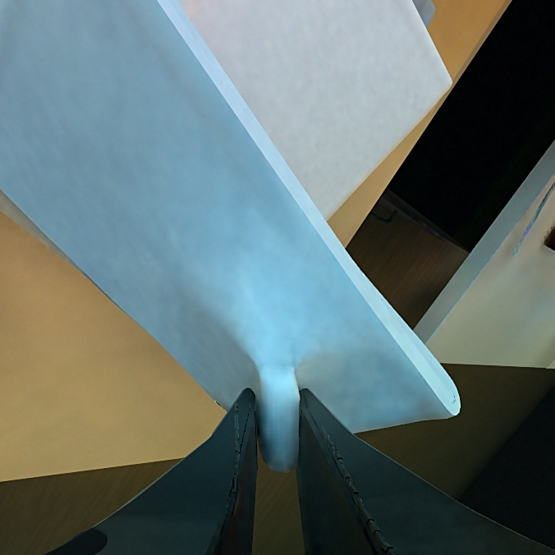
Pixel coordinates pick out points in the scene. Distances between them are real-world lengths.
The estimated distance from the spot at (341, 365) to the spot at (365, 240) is 1791 mm.
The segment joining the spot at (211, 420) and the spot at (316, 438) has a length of 410 mm.
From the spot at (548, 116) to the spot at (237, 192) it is 940 mm.
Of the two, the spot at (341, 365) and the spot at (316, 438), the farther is the spot at (341, 365).
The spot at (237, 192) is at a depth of 94 mm.
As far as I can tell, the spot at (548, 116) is 847 mm from the camera.
